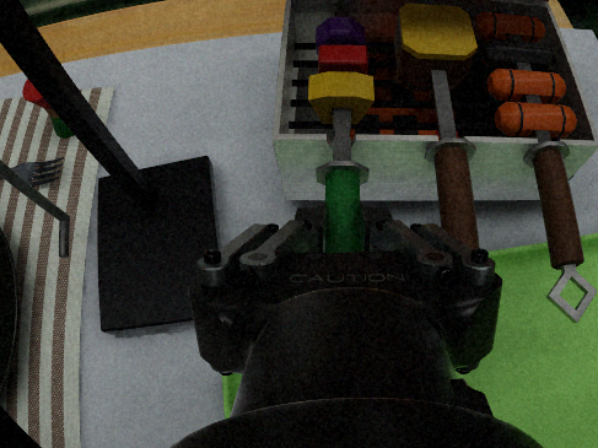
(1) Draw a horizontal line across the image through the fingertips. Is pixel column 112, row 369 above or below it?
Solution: Pixel column 112, row 369 appears below the fingertips in the image.
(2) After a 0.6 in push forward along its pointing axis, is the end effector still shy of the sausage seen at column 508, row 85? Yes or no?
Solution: yes
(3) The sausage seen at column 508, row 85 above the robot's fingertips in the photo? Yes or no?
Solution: Yes.
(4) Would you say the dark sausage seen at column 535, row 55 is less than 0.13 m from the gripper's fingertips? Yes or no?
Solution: no
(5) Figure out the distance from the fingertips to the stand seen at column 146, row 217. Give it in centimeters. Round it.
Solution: Estimated at 15 cm.
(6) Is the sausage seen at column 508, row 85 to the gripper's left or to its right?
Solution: I'm going with right.
